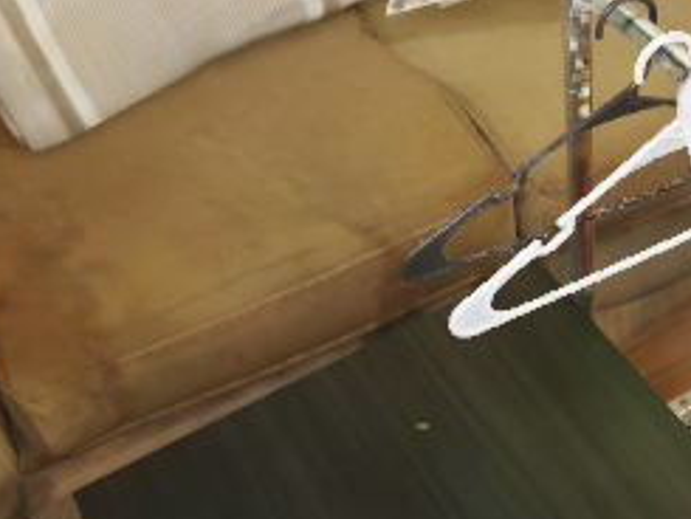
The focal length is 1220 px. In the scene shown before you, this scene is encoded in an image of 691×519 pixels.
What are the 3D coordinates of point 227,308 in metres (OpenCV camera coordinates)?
(-0.131, 0.055, 1.363)

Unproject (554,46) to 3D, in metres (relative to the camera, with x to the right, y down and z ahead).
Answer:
(0.279, -0.285, 1.619)

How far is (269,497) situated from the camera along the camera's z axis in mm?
1193

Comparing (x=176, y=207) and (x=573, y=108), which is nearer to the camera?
(x=573, y=108)

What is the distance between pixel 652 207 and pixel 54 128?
772mm

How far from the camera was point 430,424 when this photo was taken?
1221 millimetres

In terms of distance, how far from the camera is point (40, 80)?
1.561 m

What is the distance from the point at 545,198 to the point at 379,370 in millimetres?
326

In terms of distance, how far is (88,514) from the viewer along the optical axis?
121.3 centimetres

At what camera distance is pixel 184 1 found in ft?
5.293

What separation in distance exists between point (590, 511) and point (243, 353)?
0.451 metres

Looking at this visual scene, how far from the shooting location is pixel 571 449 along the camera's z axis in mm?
1175

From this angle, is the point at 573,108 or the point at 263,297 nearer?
the point at 573,108

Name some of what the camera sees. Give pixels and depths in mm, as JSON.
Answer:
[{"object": "striped pillow", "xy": [145, 4], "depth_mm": 1598}, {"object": "black plastic hanger", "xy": [430, 260], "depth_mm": 1058}, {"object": "white plastic hanger", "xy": [472, 317], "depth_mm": 1033}]

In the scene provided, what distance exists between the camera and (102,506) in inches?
47.93

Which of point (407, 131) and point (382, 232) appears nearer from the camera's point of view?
point (382, 232)

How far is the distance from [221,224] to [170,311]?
136 millimetres

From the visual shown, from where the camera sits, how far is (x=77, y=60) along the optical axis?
1579 mm
